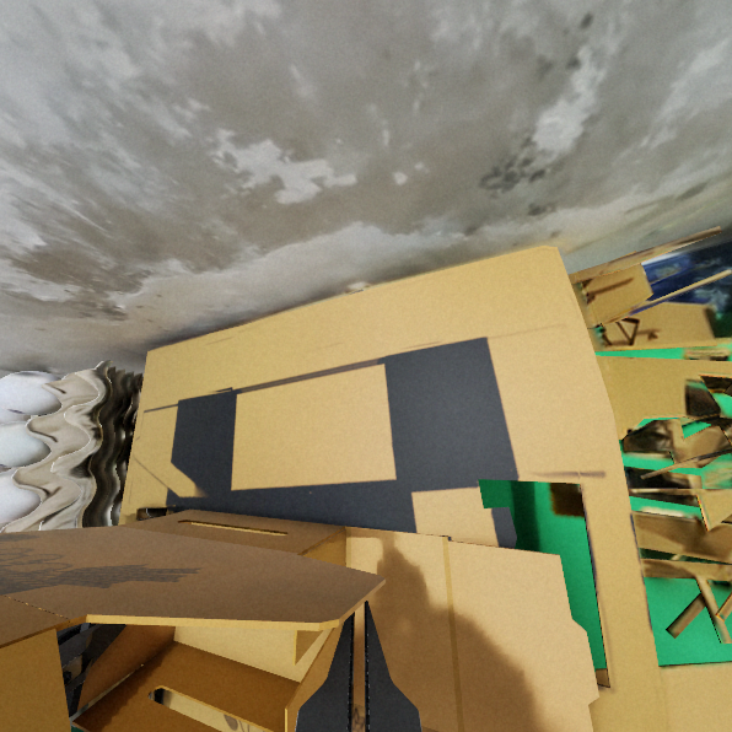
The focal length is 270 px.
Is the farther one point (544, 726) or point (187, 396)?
point (187, 396)

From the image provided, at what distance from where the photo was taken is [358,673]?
0.541 feet

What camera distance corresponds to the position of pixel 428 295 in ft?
0.682

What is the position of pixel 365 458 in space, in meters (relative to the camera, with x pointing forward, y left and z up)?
(0.193, 0.001, -0.065)

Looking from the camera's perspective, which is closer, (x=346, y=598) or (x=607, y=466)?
(x=346, y=598)

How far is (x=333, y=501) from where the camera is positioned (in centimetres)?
19.3

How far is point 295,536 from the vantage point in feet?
0.535

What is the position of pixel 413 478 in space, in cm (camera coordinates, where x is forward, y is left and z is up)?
(18.0, -3.1, -7.3)

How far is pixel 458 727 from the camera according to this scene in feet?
0.478

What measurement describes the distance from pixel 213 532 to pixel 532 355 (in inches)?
9.01

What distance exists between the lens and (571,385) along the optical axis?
0.165m

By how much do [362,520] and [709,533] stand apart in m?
0.252

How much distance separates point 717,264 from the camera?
295 millimetres

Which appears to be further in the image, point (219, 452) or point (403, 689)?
point (219, 452)

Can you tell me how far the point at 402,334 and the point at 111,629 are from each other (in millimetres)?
266

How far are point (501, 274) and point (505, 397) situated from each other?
0.289 feet

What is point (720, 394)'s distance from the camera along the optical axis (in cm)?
26.8
